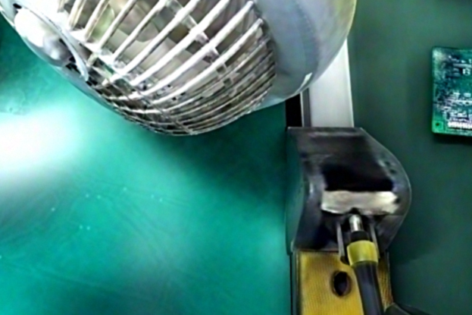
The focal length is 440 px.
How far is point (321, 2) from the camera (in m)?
0.199
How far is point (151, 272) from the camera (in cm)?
39.4
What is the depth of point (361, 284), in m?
0.300
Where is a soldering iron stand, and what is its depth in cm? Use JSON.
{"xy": [329, 176], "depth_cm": 33.4}
